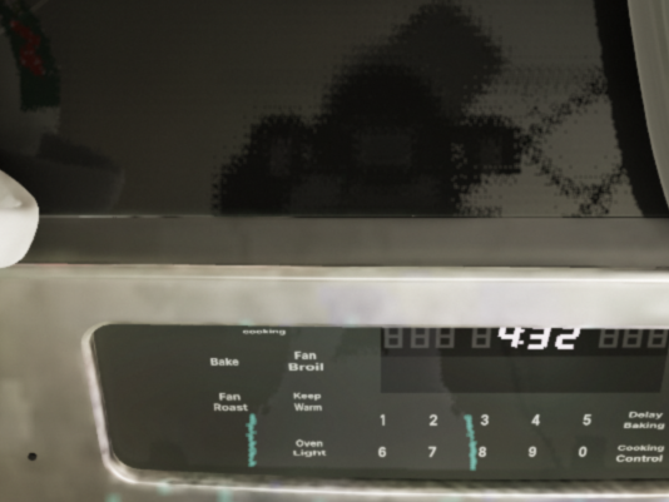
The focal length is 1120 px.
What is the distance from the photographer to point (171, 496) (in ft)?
1.354

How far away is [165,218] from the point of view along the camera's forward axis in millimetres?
351

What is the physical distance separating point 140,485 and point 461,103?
0.182m

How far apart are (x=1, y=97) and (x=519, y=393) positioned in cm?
19.6

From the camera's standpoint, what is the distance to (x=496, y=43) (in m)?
0.338

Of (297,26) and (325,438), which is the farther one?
(325,438)

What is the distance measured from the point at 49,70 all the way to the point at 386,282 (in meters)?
0.123

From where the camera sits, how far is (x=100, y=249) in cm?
35.4

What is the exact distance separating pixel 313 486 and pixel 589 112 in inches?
6.62

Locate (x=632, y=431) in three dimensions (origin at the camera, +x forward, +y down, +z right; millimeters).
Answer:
(395, 63, 105)

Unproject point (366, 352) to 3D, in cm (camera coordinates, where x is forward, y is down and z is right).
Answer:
(37.7, 3.4, 1.1)

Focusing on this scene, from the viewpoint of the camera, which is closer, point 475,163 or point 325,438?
point 475,163

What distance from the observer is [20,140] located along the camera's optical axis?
1.145 ft

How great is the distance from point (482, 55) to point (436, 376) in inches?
4.40

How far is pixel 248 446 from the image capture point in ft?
1.325

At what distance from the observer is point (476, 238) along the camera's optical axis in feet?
1.143

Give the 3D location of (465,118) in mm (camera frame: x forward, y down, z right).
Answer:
(342, -41, 40)

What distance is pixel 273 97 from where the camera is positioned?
0.344 metres

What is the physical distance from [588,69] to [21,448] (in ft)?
0.765

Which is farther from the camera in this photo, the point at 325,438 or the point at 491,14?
the point at 325,438

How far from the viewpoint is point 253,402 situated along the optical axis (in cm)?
39.1
